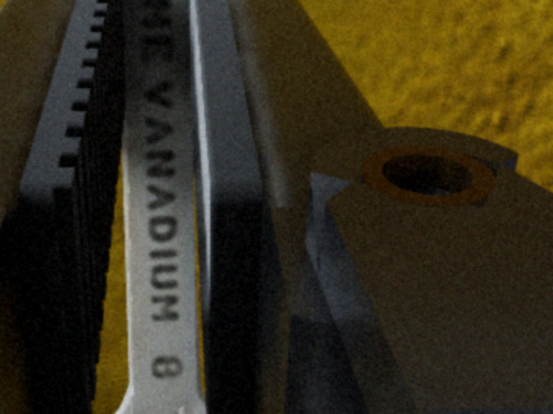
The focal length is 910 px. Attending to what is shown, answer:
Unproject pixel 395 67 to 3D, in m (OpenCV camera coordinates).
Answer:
(0.021, -0.025, 0.169)

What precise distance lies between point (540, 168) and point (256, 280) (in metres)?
0.132

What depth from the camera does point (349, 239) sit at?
3.7 cm

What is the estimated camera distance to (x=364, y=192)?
4.1 centimetres

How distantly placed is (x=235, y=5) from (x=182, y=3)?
0.030m

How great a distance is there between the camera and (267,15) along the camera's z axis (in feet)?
0.254

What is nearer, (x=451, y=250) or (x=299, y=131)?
(x=451, y=250)

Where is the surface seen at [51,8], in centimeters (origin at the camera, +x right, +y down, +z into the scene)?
(-2.0, -1.8, 7.8)

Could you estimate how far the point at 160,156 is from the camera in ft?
0.374

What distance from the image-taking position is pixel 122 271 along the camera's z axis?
17.2 centimetres

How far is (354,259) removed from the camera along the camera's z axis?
0.036 meters

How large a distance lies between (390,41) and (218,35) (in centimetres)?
9.7

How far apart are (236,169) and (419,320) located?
2.4 centimetres

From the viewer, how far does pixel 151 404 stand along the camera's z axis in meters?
0.123

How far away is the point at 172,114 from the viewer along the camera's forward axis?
0.370ft

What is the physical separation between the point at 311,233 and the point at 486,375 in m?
0.014

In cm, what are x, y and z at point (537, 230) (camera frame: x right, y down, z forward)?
(1.1, 0.1, 3.9)

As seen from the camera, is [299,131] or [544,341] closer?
[544,341]

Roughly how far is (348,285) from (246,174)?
0.060 ft

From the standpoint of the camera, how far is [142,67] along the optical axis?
0.364ft
